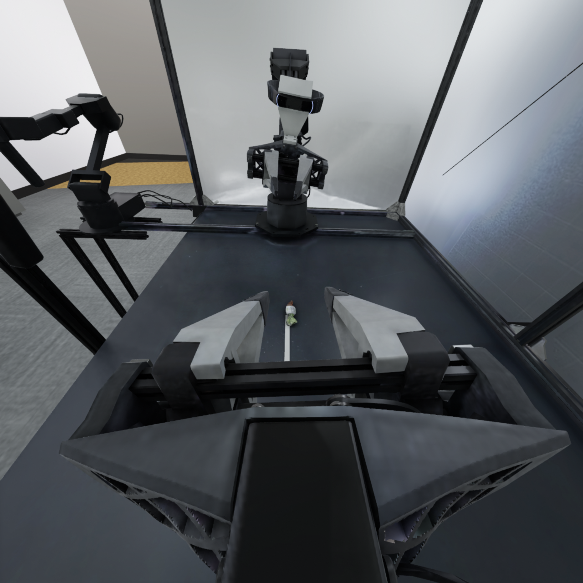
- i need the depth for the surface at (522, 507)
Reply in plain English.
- It's about 24.0 centimeters away.
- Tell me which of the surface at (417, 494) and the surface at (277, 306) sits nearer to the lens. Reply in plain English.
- It looks like the surface at (417, 494) is nearer.
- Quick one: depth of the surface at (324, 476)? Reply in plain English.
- It's roughly 4.4 centimeters from the lens.
